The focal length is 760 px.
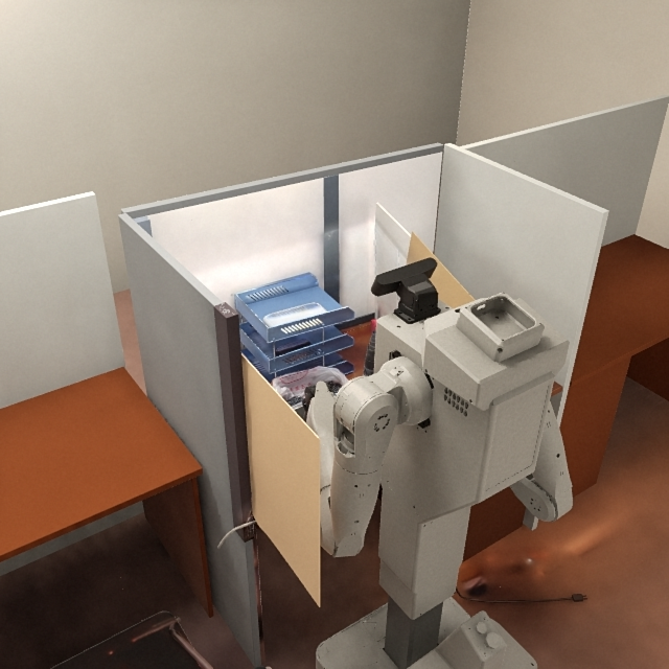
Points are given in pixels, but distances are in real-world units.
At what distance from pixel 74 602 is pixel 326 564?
3.102 ft

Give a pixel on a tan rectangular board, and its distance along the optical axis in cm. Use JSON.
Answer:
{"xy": [277, 442], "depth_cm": 184.7}

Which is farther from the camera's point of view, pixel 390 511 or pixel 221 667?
pixel 221 667

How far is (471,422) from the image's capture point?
1.565m

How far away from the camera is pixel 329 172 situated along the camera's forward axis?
260.4cm

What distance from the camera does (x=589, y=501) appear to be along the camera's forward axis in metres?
3.244

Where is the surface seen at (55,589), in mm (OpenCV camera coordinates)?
(-1046, 956, 2841)

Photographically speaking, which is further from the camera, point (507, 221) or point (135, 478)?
point (507, 221)

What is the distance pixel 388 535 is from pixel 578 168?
76.71 inches

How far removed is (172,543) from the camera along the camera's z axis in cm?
285.9

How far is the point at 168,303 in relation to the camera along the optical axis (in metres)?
2.129

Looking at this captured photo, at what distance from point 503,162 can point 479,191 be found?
0.276 meters

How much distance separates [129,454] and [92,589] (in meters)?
0.797

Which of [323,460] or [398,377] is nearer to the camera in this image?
[398,377]

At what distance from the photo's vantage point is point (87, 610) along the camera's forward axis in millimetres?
2763

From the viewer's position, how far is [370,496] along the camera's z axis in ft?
5.682

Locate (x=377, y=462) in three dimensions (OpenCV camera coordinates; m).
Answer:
(0.097, 0.285, 1.686)

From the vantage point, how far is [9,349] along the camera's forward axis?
2.475m
